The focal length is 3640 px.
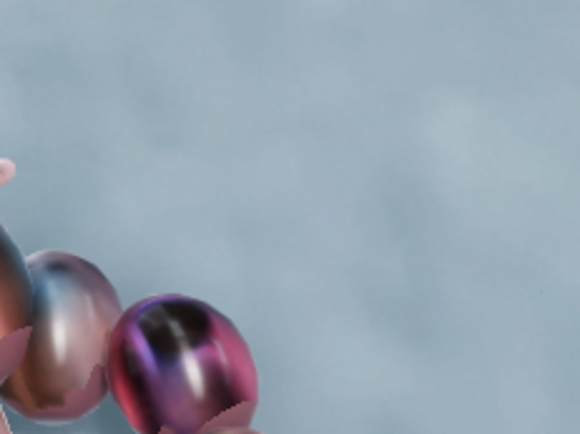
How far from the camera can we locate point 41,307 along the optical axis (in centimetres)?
34.1

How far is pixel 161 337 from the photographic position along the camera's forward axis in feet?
1.10

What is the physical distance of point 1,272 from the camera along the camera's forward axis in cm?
33.7

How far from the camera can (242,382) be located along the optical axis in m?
0.34

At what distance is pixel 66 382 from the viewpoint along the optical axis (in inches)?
13.43

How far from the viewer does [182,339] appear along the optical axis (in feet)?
1.10

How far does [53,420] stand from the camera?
1.133 ft

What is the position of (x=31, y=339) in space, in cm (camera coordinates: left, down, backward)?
(2.4, 1.2, -34.1)

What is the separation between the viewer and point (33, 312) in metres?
0.34

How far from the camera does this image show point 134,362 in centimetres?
33.6

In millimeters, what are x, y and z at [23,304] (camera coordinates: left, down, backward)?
(25, 8, -339)
